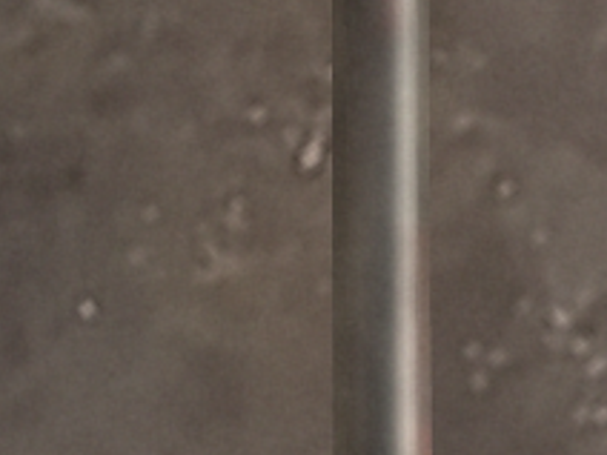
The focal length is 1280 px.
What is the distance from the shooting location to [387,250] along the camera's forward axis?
18.3cm

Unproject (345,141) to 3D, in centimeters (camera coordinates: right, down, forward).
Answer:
(0.6, -1.2, 18.6)

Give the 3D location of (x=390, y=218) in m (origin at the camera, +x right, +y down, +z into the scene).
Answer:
(0.012, -0.001, 0.183)

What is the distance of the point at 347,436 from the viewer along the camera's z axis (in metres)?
0.183

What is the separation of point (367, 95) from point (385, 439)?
1.94 inches

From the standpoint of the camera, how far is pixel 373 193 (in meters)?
0.183

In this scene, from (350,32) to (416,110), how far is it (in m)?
0.015

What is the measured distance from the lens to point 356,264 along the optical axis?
0.184 metres

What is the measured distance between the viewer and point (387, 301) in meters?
0.182

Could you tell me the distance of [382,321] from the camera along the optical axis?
182mm

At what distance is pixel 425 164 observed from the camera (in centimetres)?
18.7

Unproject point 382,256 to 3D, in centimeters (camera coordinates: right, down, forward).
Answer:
(1.1, 0.4, 18.3)

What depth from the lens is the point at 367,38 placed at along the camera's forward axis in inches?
7.30

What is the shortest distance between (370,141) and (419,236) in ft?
0.050

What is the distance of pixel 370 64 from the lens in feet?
0.607

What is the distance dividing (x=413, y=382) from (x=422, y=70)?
0.149ft
